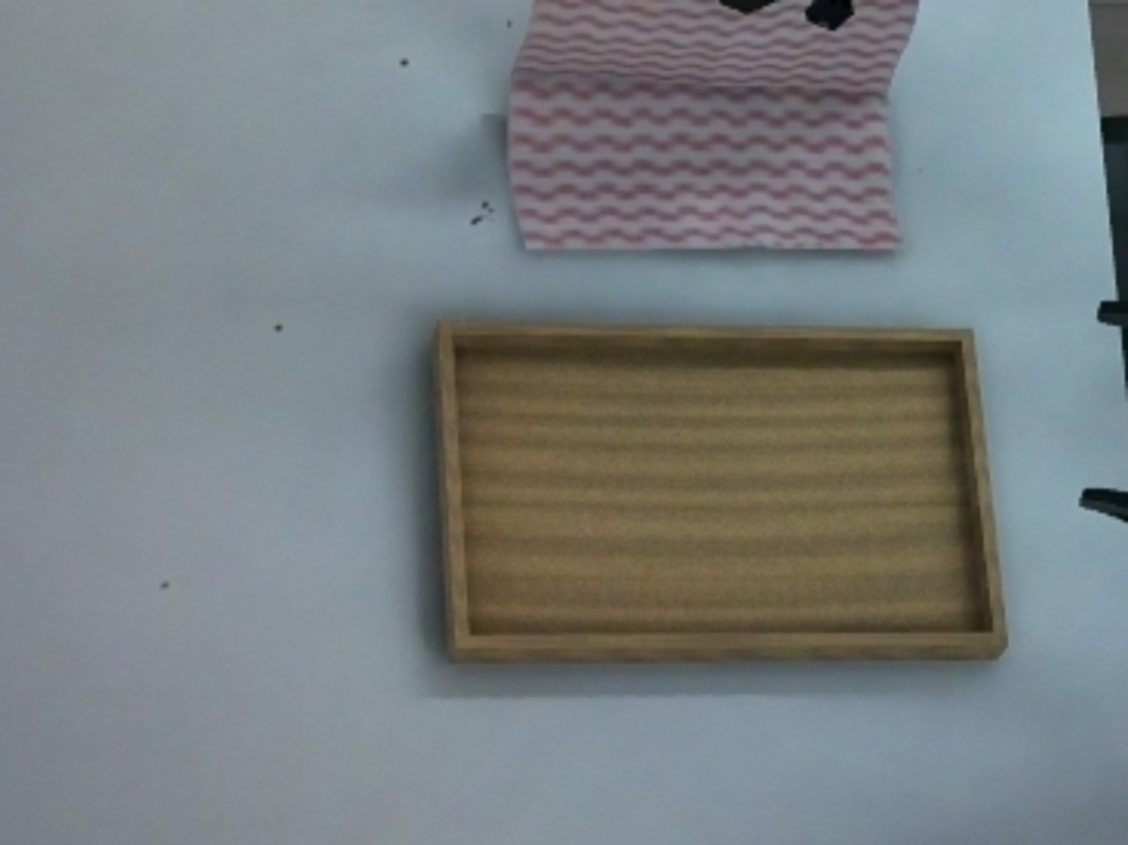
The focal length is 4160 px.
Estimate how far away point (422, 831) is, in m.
2.283
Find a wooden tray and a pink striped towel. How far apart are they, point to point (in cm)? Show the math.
Wooden tray: at (496, 646), depth ≈ 231.3 cm
Pink striped towel: at (754, 106), depth ≈ 250.9 cm
Difference across the image ≈ 33.8 cm
Depth difference = 250.9 - 231.3 = 19.6 cm
Distance = sqrt(difference across the image^2 + depth difference^2) = sqrt(33.8^2 + 19.6^2) = 39.1 cm
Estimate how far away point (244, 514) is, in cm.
233.6
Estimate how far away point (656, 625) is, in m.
2.360
